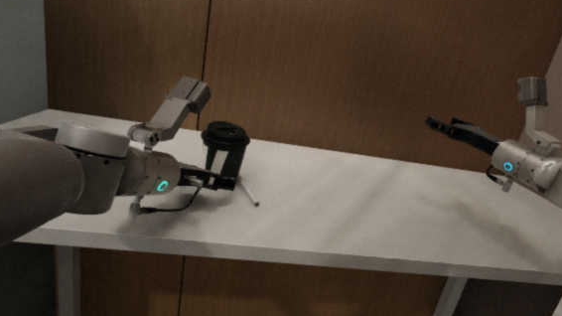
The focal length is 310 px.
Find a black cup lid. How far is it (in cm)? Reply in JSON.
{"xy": [215, 130], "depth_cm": 55.1}
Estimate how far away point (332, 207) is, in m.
0.587
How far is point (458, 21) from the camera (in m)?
0.868
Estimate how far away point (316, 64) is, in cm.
85.8
